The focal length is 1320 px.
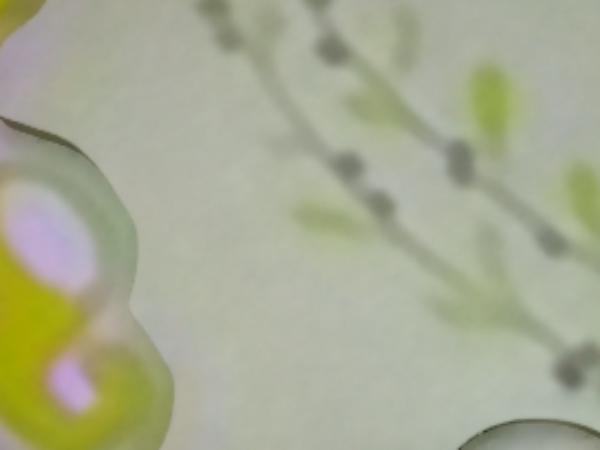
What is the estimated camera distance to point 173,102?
0.419 feet

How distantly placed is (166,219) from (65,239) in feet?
0.036

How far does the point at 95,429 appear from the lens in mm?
124

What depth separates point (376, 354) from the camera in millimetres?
120

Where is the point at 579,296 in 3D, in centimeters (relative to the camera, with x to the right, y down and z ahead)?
(2.5, 0.7, 11.9)

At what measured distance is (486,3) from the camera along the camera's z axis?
0.418 ft

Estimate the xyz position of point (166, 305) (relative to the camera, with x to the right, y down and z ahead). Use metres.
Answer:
(-0.012, 0.007, 0.123)

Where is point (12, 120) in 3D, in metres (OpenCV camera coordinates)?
(-0.027, -0.010, 0.129)

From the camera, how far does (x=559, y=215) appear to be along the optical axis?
121 mm

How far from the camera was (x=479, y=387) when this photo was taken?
0.118 metres

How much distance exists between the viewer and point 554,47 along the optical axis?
4.95 inches

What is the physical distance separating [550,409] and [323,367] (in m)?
0.021

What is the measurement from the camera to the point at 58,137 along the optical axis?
0.129 metres

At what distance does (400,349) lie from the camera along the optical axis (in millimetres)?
120
